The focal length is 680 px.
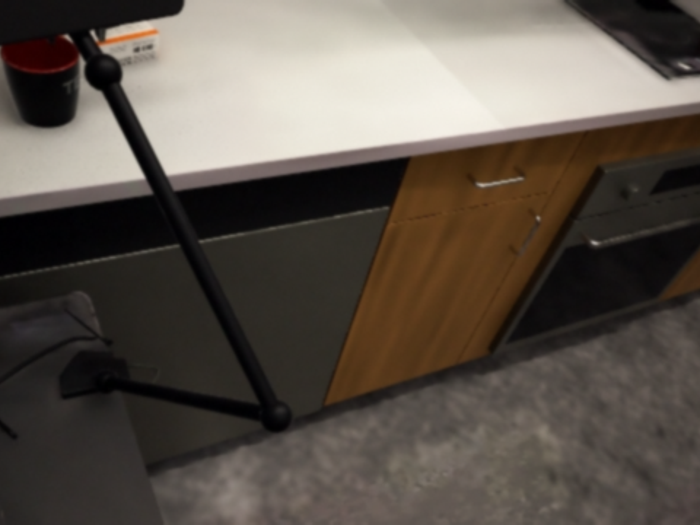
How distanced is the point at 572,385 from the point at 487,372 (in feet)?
0.79

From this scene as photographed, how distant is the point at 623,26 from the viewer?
1.43 metres

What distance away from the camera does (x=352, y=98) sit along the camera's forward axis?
1.03 metres

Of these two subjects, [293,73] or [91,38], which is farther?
[293,73]

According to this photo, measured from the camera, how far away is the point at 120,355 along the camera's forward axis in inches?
41.91

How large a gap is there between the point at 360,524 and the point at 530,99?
3.101 feet

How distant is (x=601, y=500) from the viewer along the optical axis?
1.65 metres

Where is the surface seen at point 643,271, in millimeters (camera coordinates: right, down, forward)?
(745, 24, 1753)

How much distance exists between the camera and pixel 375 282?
1.25 metres

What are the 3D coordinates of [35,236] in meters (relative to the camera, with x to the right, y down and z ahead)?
(-0.389, -0.032, 0.820)

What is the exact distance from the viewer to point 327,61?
1087mm

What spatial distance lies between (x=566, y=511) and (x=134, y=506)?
123.7 cm

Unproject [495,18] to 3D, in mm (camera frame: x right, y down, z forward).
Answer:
(284, -479, 1340)

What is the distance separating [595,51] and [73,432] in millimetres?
1148

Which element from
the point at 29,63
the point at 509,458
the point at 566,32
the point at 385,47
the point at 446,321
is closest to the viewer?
the point at 29,63

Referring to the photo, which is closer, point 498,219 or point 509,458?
point 498,219

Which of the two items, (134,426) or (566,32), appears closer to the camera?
(134,426)

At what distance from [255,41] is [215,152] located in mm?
306

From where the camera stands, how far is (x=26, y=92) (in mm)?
780

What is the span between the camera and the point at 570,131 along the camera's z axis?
1146mm

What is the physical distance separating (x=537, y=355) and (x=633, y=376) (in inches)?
11.16

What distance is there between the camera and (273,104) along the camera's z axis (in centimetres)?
97.1

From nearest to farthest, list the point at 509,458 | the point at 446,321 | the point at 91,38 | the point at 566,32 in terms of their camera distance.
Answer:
the point at 91,38
the point at 566,32
the point at 446,321
the point at 509,458
